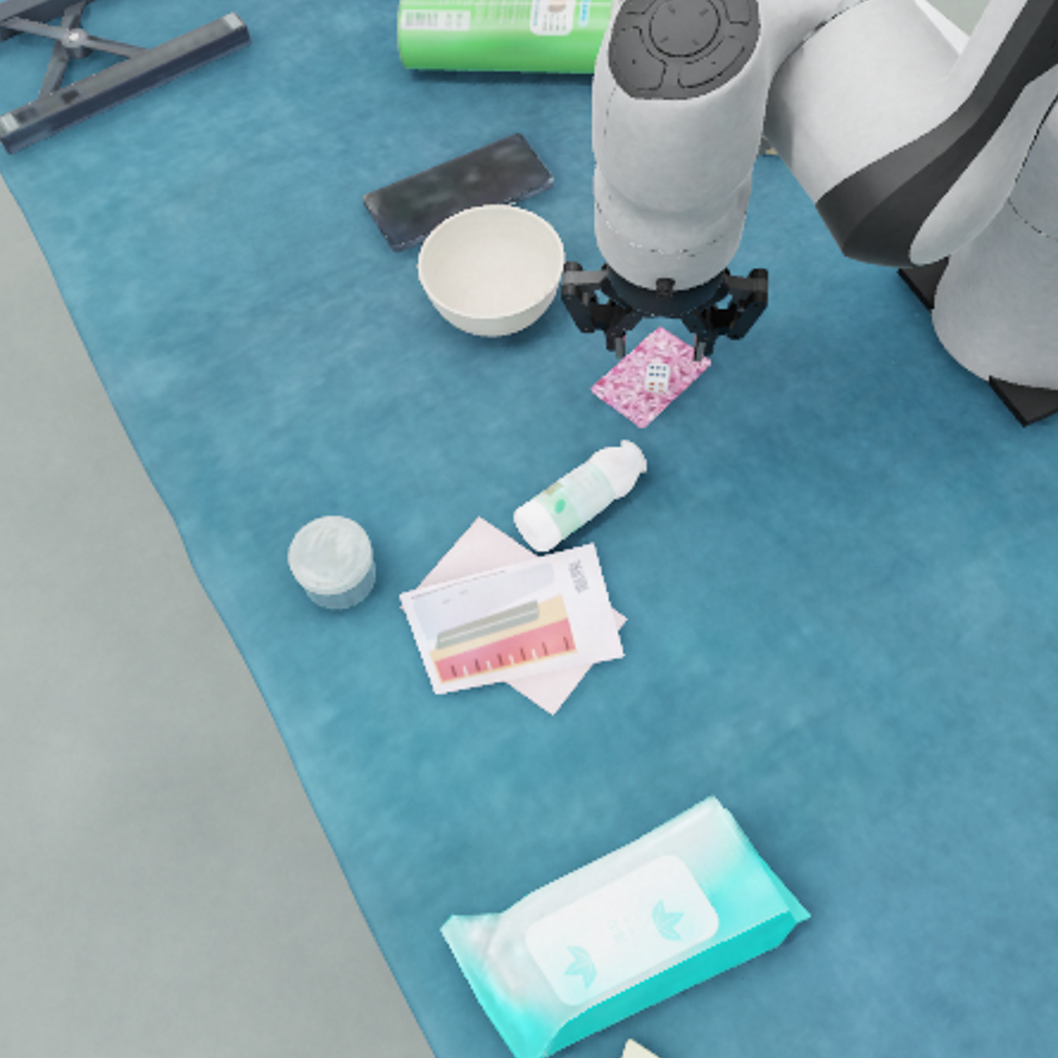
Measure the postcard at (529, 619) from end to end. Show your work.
Actual size ≈ 14.0 cm
Endpoints: (418, 649), (608, 599)
Apparent size = √((608 - 418)² + (649 - 599)²) = 196 px
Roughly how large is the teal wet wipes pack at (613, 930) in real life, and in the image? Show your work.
Actual size ≈ 18.8 cm
Endpoints: (478, 996), (762, 860)
Apparent size = √((762 - 478)² + (996 - 860)²) = 315 px
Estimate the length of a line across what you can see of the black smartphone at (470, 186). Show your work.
Actual size ≈ 15.8 cm
Endpoints: (376, 225), (539, 159)
Apparent size = √((539 - 376)² + (225 - 159)²) = 176 px
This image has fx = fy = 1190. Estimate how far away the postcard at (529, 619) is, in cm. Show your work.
Distance from the camera = focal length × actual size / apparent size = 1190 × 14.0 / 196 = 85.0 cm
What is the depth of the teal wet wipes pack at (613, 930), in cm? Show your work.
Distance from the camera = focal length × actual size / apparent size = 1190 × 18.8 / 315 = 71.0 cm
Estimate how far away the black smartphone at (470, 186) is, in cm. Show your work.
Distance from the camera = focal length × actual size / apparent size = 1190 × 15.8 / 176 = 106.8 cm
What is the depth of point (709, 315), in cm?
81.5
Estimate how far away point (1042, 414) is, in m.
0.891
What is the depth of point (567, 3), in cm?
106.3
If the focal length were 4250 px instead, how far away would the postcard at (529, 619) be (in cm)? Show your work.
Distance from the camera = focal length × actual size / apparent size = 4250 × 14.0 / 196 = 303.6 cm
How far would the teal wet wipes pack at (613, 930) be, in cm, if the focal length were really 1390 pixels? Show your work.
Distance from the camera = focal length × actual size / apparent size = 1390 × 18.8 / 315 = 83.0 cm
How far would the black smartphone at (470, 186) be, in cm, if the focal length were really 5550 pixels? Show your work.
Distance from the camera = focal length × actual size / apparent size = 5550 × 15.8 / 176 = 498.2 cm
